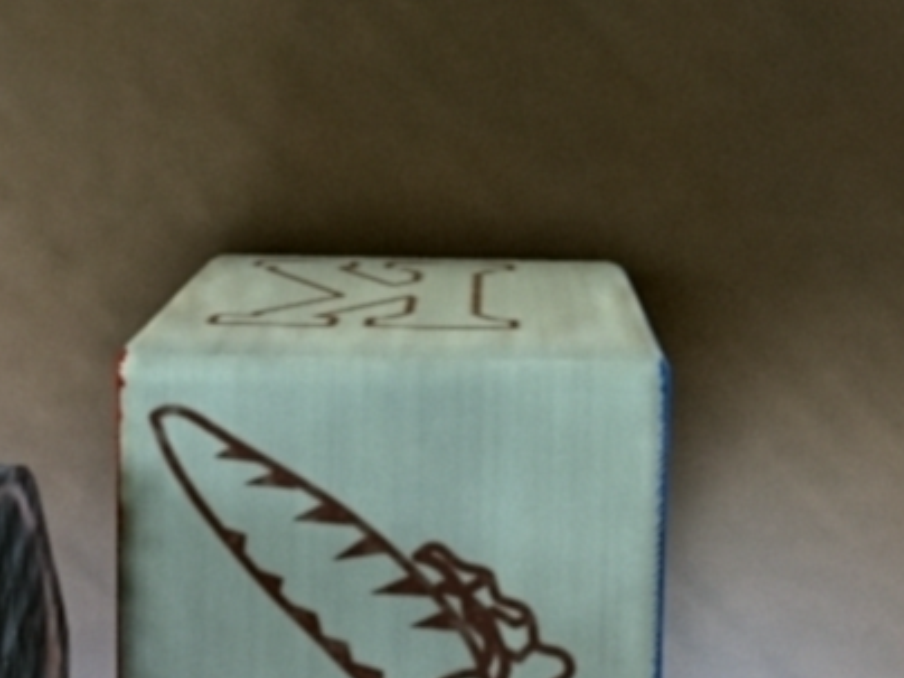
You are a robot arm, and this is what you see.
how far ahead along the gripper direction is the surface at 435,262
[cm]
3 cm
Tool tip moves 1.5 cm along its heading. Still short of the surface at 775,390 afterwards?
(1) Yes
(2) No
(1)
gripper has to go right for the surface at 775,390?
(1) No
(2) Yes
(2)
